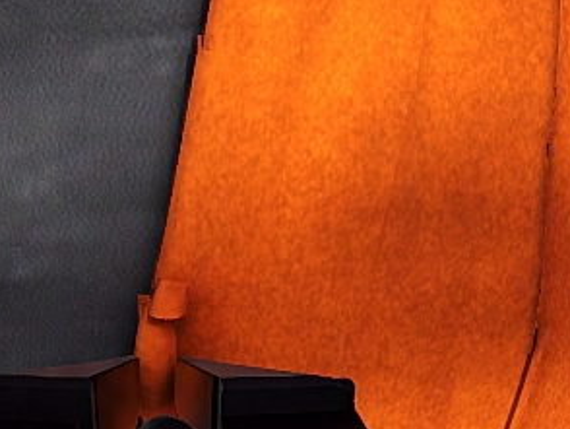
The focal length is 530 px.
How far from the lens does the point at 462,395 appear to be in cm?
17.8

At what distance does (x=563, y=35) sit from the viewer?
6.45 inches

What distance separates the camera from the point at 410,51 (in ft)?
0.534

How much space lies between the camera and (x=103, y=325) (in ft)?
0.580

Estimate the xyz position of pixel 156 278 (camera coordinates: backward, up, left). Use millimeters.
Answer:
(-169, -21, 42)

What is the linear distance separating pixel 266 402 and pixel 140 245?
8.9 centimetres

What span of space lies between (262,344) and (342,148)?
0.070m

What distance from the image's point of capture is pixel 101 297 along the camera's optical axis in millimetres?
175

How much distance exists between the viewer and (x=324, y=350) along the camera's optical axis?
17.6 cm

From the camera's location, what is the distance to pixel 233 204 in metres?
0.167

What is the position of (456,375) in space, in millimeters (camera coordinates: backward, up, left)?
(-177, -55, -63)

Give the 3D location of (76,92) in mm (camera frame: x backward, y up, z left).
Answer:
(-165, 42, 69)

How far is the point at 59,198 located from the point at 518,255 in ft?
0.524

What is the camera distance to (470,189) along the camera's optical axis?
0.168 meters

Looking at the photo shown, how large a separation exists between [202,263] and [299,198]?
38 mm

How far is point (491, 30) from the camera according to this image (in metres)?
0.161
